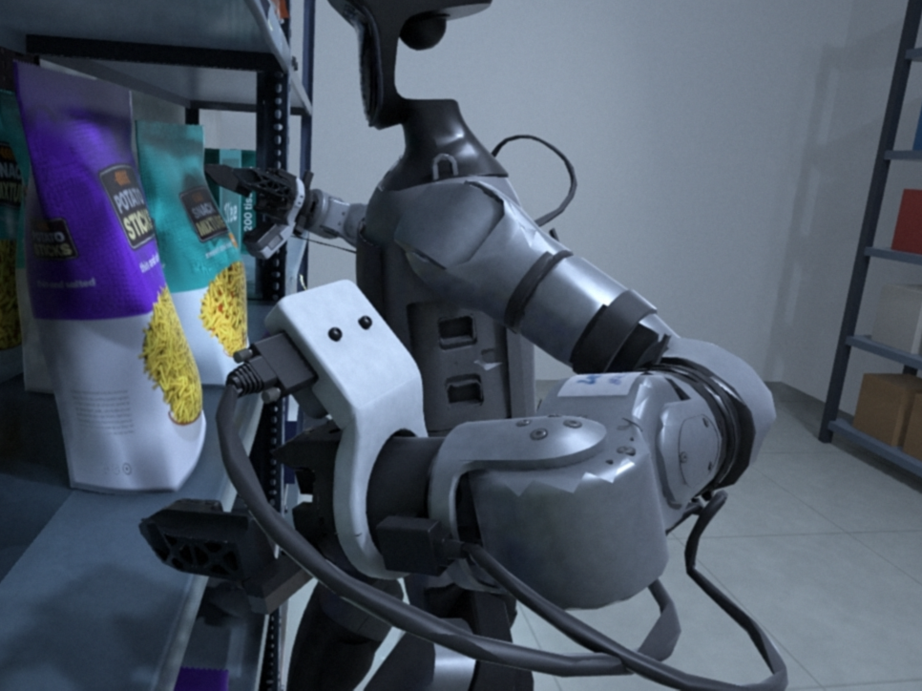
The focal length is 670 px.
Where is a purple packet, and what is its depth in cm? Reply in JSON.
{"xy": [81, 212], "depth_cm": 39.9}
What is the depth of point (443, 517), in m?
0.23
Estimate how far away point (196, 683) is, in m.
0.46
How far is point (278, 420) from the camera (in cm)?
113.2
